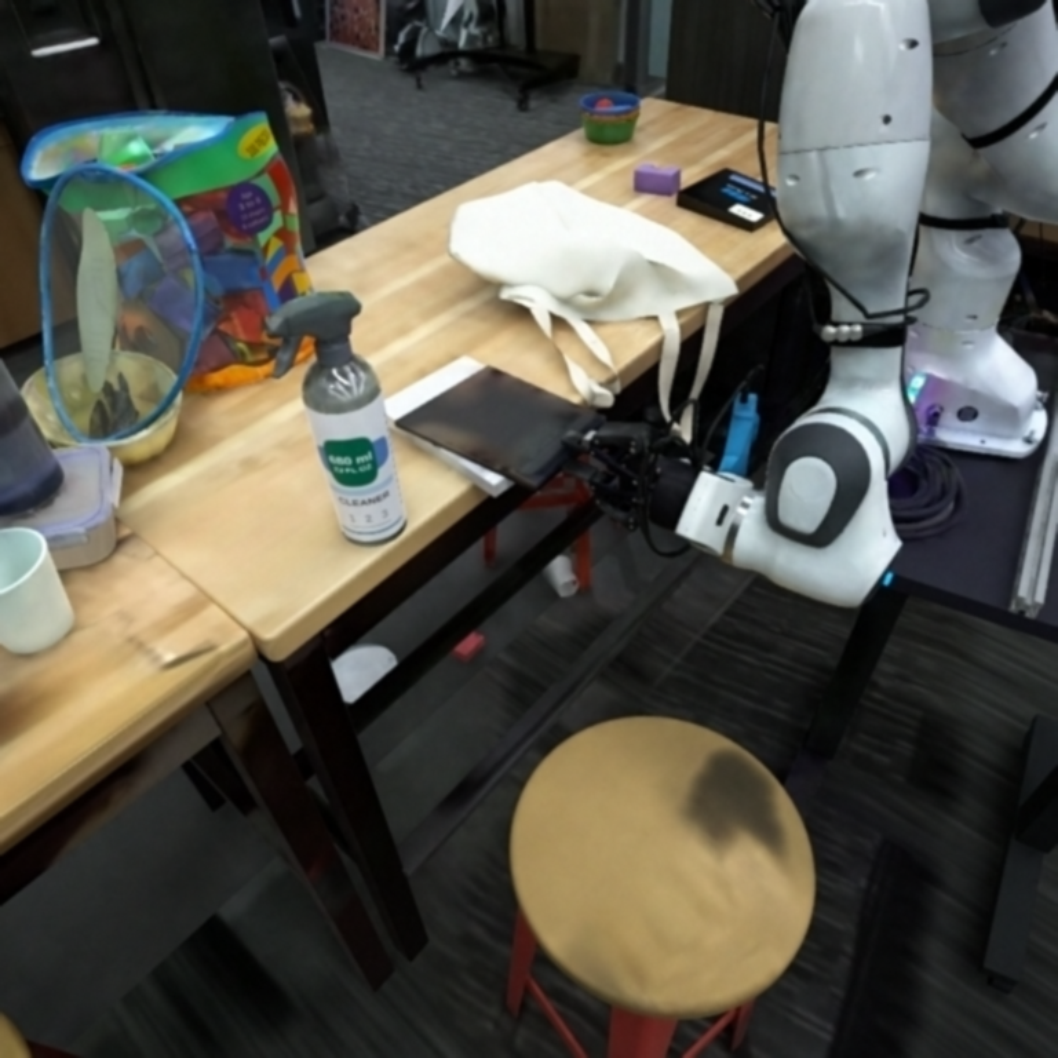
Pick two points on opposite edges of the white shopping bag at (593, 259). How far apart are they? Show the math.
Real span ≈ 39.9 cm
Opposite edges: (453, 216), (724, 299)
Span in the image = sqrt((724 - 453)^2 + (299 - 216)^2) = 283 px
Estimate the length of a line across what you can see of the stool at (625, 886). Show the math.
Real span ≈ 32.9 cm
Opposite edges: (512, 885), (815, 890)
Span in the image = sqrt((815 - 512)^2 + (890 - 885)^2) = 303 px
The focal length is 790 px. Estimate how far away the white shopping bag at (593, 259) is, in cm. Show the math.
Depth = focal length * real span / span in the image = 790 * 39.9 / 283 = 111.4 cm
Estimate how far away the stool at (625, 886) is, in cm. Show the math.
Depth = focal length * real span / span in the image = 790 * 32.9 / 303 = 85.8 cm
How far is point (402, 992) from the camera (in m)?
1.417
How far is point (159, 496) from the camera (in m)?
0.883
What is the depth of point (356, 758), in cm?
98.6
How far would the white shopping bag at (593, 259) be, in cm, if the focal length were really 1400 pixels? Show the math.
Depth = focal length * real span / span in the image = 1400 * 39.9 / 283 = 197.4 cm
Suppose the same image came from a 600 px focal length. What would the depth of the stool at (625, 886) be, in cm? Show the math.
Depth = focal length * real span / span in the image = 600 * 32.9 / 303 = 65.1 cm
